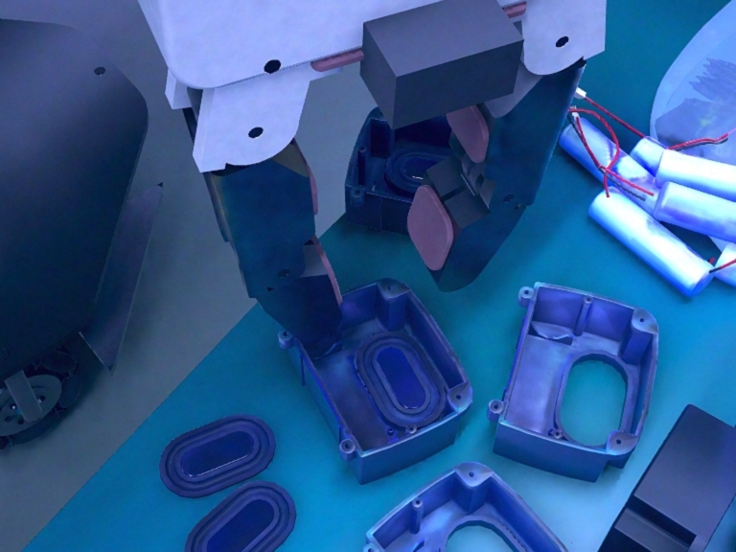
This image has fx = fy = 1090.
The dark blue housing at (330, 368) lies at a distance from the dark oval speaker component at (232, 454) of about 6 centimetres.
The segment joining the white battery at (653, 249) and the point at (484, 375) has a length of 10 centimetres.
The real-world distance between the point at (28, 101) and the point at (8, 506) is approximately 46 centimetres.
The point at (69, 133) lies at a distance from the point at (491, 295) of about 80 centimetres.
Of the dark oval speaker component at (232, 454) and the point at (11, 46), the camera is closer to the dark oval speaker component at (232, 454).
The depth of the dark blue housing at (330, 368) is 50 centimetres.
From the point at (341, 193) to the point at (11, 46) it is 47 centimetres.
